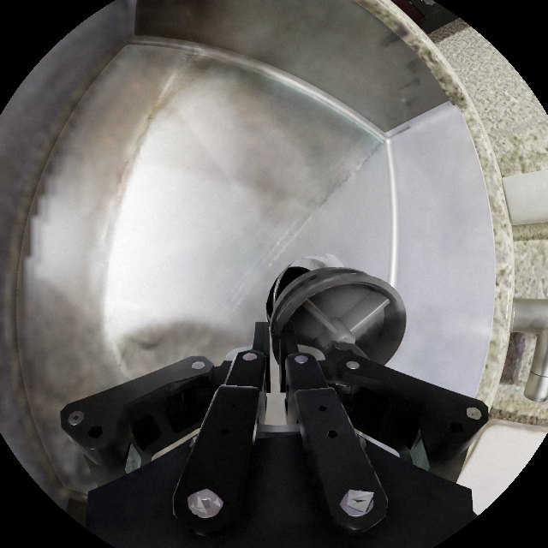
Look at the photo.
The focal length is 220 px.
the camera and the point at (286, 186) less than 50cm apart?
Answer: yep
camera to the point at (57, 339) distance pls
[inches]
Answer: 4.0in
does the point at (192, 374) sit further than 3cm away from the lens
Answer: yep
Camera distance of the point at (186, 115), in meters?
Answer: 0.145m
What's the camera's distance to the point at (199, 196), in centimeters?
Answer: 15.5cm
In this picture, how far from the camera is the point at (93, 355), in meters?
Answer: 0.116m
